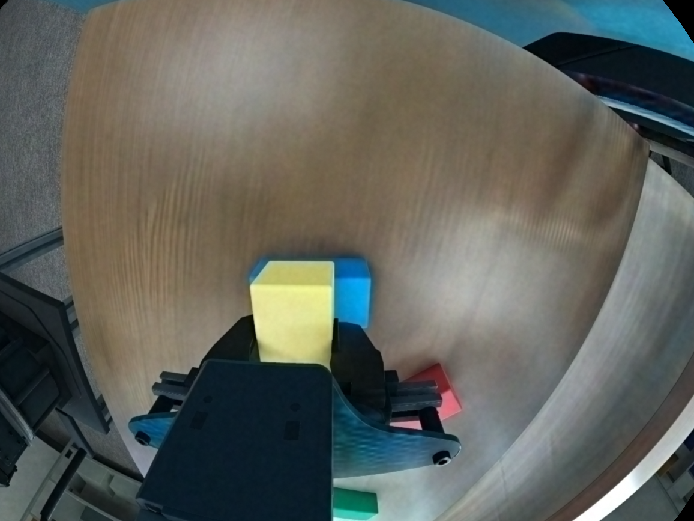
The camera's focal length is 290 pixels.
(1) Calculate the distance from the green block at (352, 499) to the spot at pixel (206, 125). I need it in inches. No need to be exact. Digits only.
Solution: 15
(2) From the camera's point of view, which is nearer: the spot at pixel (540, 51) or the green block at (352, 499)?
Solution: green block at (352, 499)
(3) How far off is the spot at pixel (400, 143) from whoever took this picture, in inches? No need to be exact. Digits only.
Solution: 6
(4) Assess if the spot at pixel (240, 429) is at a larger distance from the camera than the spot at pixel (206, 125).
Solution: No.
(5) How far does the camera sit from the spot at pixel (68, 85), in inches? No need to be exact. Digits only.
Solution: 25
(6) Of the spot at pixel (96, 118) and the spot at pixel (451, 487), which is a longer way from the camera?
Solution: spot at pixel (451, 487)
